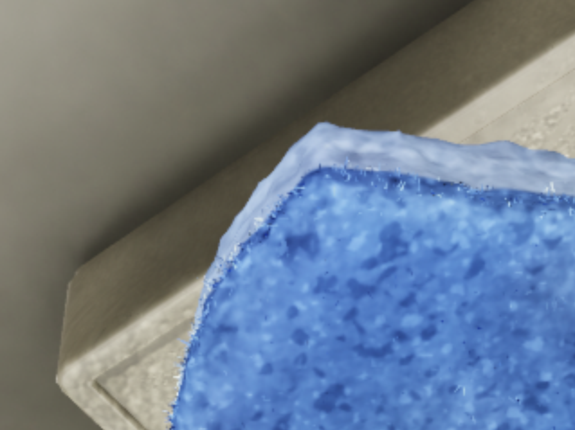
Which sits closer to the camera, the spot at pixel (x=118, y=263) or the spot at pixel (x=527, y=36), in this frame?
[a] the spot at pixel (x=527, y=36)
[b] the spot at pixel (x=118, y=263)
[a] the spot at pixel (x=527, y=36)
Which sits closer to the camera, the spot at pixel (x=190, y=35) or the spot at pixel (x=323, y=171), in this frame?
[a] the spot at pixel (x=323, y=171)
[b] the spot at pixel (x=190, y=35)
[a] the spot at pixel (x=323, y=171)
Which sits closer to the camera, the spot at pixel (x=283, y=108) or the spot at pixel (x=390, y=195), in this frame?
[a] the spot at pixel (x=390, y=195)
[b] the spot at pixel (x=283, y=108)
[a] the spot at pixel (x=390, y=195)
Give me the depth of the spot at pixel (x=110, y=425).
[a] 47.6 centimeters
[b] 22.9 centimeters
[b] 22.9 centimeters
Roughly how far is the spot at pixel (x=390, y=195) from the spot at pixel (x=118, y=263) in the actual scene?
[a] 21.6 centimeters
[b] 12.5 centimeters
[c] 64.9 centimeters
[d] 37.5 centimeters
[b] 12.5 centimeters
